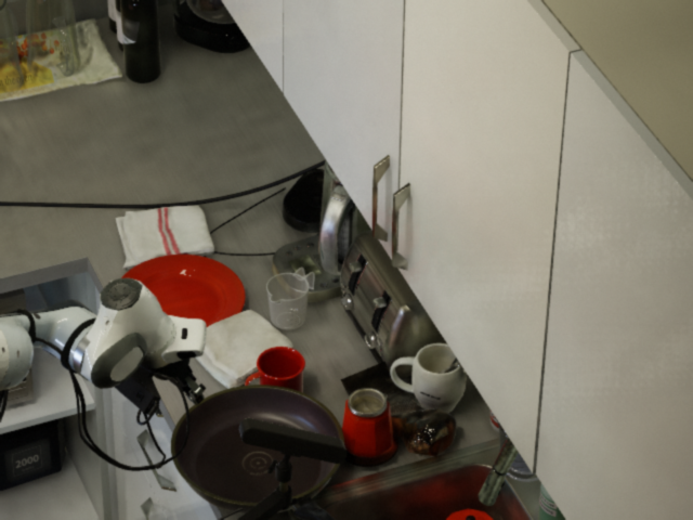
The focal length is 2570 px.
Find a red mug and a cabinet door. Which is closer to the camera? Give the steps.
Red mug: pixel (282, 374), depth ≈ 485.2 cm
Cabinet door: pixel (463, 250), depth ≈ 402.0 cm
Comparison: 402.0 < 485.2
Closer: cabinet door
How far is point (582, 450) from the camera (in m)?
3.760
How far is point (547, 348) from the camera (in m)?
3.792
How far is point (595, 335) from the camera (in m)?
3.611
